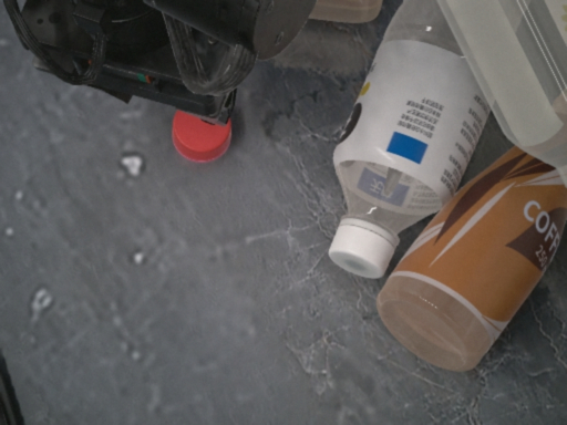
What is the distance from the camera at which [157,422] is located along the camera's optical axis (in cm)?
106.1

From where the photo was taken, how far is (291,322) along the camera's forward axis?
3.545ft

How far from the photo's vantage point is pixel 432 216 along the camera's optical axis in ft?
3.614

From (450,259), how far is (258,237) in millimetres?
113

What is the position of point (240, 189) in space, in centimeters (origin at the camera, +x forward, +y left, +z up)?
(110.2, 2.2, 1.2)

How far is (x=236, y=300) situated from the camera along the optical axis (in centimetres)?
108.3

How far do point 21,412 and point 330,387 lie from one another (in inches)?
6.00

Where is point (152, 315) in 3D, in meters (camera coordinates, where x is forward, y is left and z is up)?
(1.079, 0.065, -0.052)

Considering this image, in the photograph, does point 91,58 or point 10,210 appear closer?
point 91,58

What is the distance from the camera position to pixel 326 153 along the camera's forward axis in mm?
1110

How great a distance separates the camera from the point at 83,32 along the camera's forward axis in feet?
3.261

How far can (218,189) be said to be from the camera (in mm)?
1101

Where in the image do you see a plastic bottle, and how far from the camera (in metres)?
[453,259], 1.028 metres

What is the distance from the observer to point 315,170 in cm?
110.7

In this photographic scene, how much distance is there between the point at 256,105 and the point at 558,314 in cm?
18.8

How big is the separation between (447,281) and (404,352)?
0.069 m
